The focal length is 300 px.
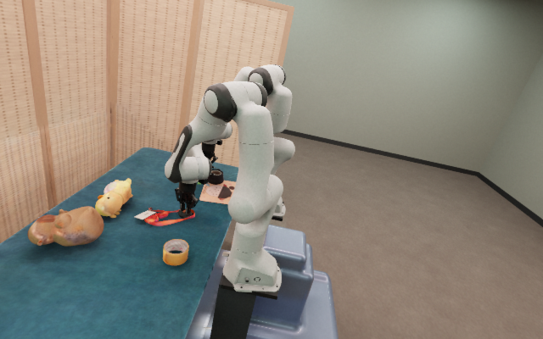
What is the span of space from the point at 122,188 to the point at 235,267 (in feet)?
2.155

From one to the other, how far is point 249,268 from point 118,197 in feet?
2.159

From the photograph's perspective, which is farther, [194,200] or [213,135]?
[194,200]

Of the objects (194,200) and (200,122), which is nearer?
(200,122)

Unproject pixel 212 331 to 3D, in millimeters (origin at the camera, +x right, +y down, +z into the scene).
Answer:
(-232, 638, 1176)

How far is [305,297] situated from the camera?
1308 millimetres

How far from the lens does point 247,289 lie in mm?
1054

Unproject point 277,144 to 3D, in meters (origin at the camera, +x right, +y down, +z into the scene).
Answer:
(0.030, -0.118, 1.412)

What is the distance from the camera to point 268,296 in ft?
3.476

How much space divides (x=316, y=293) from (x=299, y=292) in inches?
13.74

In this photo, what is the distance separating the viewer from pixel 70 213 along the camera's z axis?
1.076 metres

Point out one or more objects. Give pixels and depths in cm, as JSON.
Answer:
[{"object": "brown plush toy", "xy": [64, 227], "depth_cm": 102.3}, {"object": "orange lanyard", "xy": [150, 219], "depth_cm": 128.9}, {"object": "yellow plush toy", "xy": [113, 204], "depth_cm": 124.9}]

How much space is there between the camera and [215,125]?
1.029 metres

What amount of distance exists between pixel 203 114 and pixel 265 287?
2.129 feet

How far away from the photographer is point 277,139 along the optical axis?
142.9cm

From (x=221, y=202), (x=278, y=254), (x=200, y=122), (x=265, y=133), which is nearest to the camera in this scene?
(x=265, y=133)

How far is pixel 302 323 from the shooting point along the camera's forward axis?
1404 millimetres

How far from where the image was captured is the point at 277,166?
1.459 m
